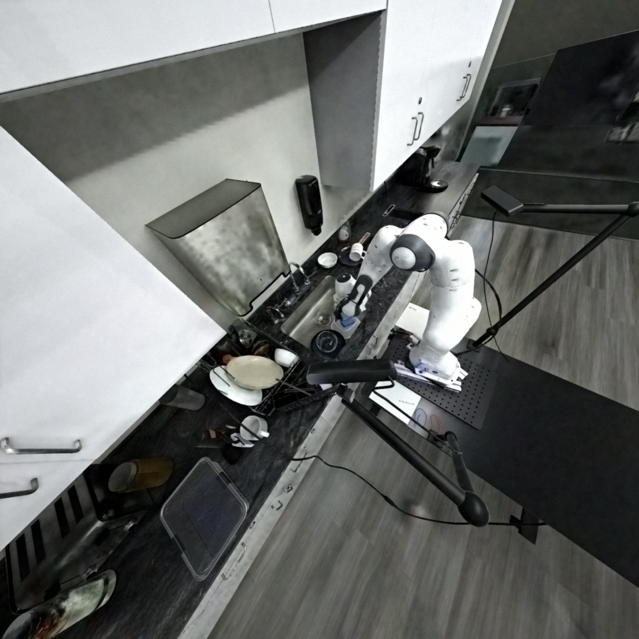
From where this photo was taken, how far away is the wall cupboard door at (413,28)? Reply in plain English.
Depth: 68.6 centimetres.
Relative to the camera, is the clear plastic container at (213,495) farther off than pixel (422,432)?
No
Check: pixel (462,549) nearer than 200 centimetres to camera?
Yes
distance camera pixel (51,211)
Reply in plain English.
Around 26.3 centimetres.
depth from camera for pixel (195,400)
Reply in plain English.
I'd estimate 89.7 centimetres.
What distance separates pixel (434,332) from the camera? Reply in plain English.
I'd say 63.5 centimetres.
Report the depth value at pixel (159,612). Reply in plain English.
60.0 centimetres.
